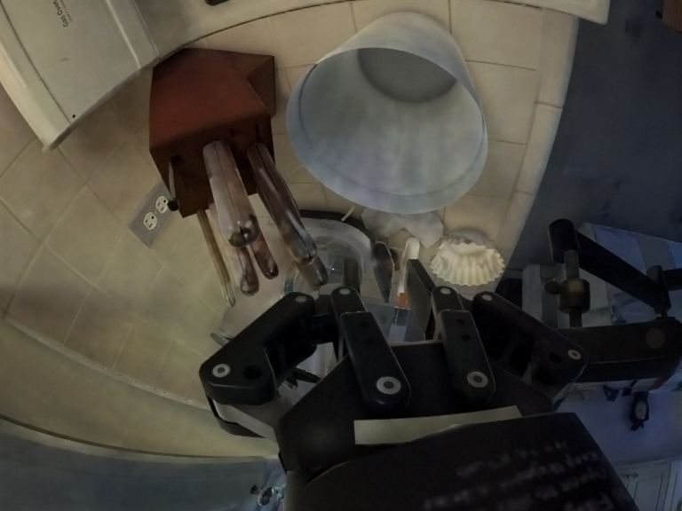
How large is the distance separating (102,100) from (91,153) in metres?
0.14

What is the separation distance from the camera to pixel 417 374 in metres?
0.08

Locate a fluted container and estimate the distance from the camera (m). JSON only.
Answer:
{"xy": [478, 247], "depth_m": 0.548}

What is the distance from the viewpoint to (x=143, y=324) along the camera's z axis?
45.1cm

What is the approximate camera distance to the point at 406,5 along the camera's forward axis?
24.2 cm

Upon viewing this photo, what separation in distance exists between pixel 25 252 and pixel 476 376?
0.48 metres

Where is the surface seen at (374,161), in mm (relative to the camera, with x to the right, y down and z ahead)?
(33, -92, 280)

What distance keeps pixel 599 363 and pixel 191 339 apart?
0.67 m

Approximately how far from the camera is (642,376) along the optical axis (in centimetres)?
11.3

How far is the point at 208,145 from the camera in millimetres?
242

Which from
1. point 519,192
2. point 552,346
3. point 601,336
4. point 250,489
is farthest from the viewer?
point 519,192

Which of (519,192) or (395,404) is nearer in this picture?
(395,404)

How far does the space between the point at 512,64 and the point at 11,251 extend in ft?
2.17

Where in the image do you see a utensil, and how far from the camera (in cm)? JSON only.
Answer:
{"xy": [228, 287], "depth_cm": 26.0}

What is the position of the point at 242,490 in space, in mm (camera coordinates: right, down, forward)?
(-118, 282, 266)

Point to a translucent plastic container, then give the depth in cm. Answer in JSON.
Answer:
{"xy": [349, 131], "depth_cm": 28.1}

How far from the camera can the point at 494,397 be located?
0.07 metres

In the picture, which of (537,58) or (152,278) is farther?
(152,278)

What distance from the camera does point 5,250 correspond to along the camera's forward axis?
0.20 m

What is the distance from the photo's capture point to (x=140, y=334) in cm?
44.5
